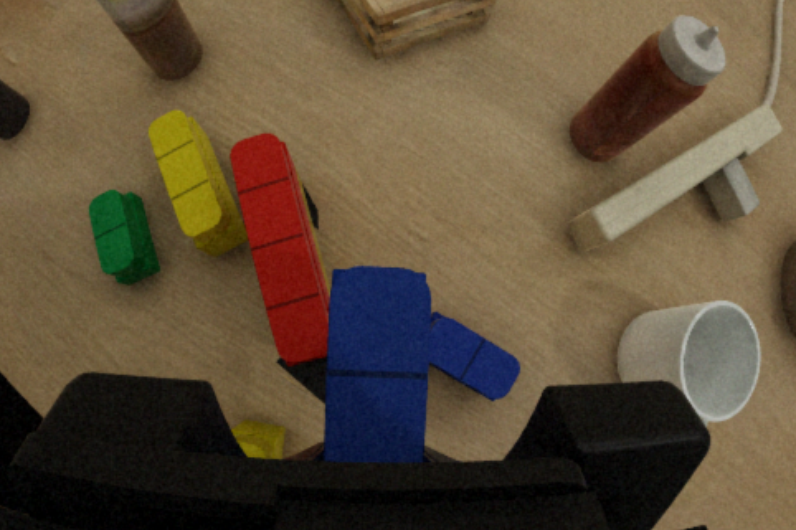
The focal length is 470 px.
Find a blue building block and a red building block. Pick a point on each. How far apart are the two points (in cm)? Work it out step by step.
Blue building block: at (374, 357), depth: about 12.9 cm
Red building block: at (306, 288), depth: about 23.2 cm
Offset in the image plane: about 4.1 cm
Depth offset = 23.2 - 12.9 = 10.3 cm
Total distance = sqrt(offset in the image plane^2 + depth offset^2) = sqrt(4.1^2 + 10.3^2) = 11.1 cm
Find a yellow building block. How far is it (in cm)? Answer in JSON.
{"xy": [220, 230], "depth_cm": 28.3}
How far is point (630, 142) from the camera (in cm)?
29.0
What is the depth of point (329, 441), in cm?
12.7
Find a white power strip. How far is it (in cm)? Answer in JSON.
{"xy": [656, 184], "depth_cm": 29.1}
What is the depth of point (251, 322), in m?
0.325
